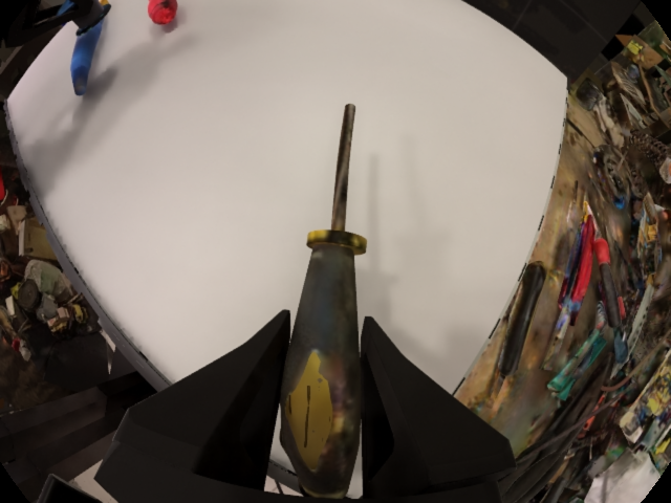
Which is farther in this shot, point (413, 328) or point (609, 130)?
point (609, 130)

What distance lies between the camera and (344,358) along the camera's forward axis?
0.297 ft

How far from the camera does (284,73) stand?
0.186 metres

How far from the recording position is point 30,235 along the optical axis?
2.243 ft

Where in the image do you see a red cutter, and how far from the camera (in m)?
(574,291), 0.197 m

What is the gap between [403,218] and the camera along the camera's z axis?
0.168m

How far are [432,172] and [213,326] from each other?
176mm

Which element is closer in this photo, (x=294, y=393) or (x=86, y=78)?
(x=294, y=393)

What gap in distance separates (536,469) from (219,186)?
39.8 centimetres

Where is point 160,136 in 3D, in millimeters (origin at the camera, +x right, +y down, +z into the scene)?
(-140, -92, 175)

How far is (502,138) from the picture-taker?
0.602 feet

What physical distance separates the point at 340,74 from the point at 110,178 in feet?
0.686

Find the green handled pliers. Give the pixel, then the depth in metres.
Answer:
(564, 379), 0.180 metres

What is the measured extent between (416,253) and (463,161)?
8.1 cm

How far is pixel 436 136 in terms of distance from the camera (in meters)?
0.180

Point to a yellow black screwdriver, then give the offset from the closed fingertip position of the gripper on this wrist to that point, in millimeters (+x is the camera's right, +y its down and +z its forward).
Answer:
[309, 387], offset (-5, 16, -25)

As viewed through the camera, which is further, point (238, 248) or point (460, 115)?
point (460, 115)

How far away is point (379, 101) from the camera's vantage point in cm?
18.3

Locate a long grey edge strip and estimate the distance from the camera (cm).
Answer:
(68, 267), 14.8 cm

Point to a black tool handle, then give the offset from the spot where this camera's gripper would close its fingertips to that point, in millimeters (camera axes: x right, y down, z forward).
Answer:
(521,320), offset (162, 28, 80)

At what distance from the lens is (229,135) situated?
17.5cm

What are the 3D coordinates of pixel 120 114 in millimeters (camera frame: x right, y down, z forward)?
(-205, -130, 179)
